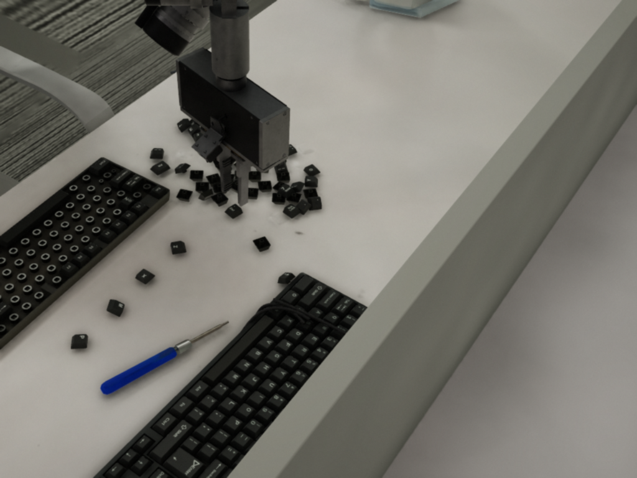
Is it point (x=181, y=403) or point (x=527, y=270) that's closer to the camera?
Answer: point (x=181, y=403)
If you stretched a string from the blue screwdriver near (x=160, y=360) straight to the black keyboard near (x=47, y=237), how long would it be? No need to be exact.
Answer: 26 centimeters
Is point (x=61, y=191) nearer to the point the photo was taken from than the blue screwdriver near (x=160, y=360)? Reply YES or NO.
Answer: NO
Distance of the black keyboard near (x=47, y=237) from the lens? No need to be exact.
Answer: 111 centimeters
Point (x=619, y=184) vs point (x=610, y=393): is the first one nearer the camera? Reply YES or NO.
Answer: NO
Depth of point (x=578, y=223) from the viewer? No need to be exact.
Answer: 119 centimeters
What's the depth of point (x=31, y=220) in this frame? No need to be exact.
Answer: 111 centimeters
